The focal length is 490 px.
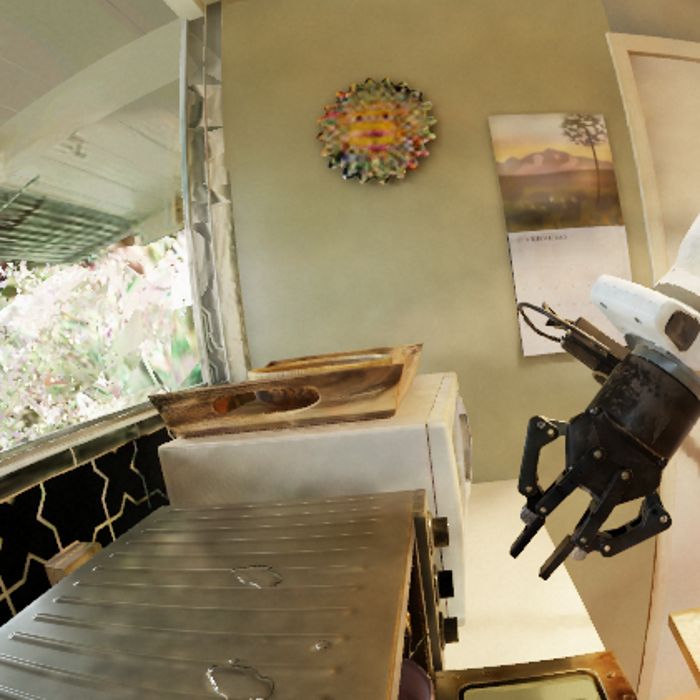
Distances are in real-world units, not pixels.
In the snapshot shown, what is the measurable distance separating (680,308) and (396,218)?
0.972 metres

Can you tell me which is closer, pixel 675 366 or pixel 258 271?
pixel 675 366

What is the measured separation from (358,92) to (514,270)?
1.953 ft

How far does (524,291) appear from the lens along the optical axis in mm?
1112

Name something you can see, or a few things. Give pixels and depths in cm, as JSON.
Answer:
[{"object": "wooden tray", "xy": [236, 399], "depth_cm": 88.2}, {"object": "sun wall ornament", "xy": [361, 127], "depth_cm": 111.7}]

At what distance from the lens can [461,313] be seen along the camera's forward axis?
1.156 meters

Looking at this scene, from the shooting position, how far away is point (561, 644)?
19.72 inches

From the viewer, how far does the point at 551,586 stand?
2.116ft

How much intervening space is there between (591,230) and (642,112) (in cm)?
38.2

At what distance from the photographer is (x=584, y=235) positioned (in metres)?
1.077

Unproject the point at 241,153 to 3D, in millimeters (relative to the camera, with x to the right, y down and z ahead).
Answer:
(-294, -522, 1223)

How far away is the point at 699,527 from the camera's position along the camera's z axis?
1.083 m

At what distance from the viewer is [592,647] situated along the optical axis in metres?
0.476

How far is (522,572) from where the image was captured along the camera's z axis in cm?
70.4

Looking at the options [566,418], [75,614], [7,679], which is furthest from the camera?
[566,418]

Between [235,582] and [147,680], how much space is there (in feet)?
0.383

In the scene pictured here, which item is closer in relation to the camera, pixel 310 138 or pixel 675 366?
pixel 675 366

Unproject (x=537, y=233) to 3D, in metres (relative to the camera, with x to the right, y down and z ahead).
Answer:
(0.441, -0.288, 1.098)
